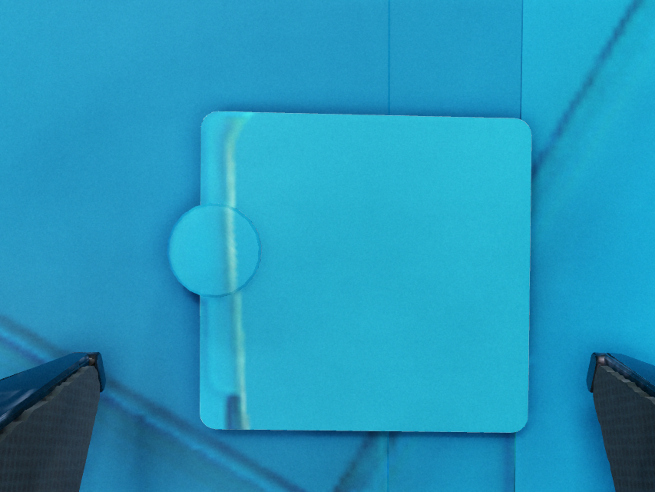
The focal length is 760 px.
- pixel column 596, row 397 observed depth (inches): 4
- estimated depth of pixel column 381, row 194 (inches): 4
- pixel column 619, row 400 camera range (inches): 4
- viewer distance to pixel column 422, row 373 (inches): 4
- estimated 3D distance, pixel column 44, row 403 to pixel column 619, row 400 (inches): 3
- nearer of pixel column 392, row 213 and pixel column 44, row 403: pixel column 44, row 403
